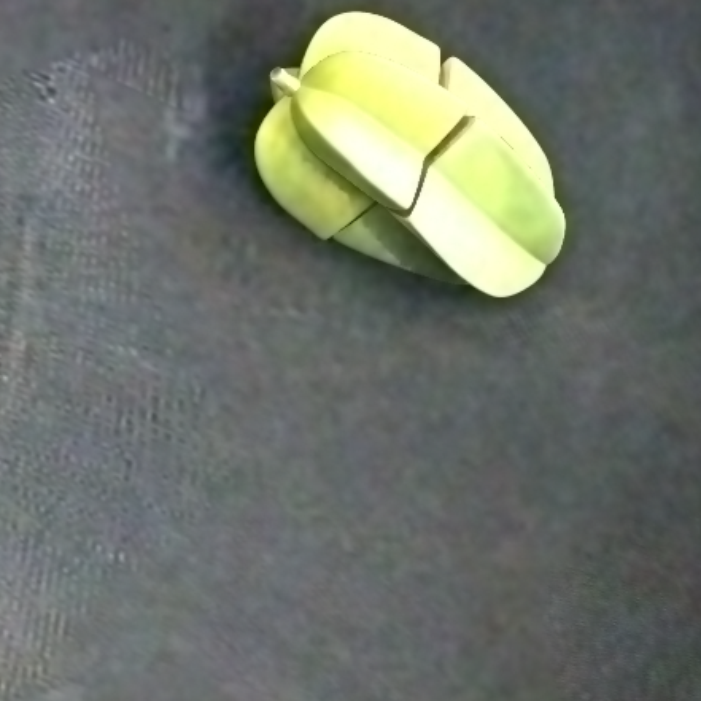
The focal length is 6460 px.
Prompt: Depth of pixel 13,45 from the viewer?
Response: Depth: 138 cm.

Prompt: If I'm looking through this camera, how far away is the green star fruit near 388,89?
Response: Looks like 139 cm.

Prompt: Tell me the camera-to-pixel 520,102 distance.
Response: About 147 cm from the camera.

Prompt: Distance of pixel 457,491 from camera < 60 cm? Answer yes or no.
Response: No

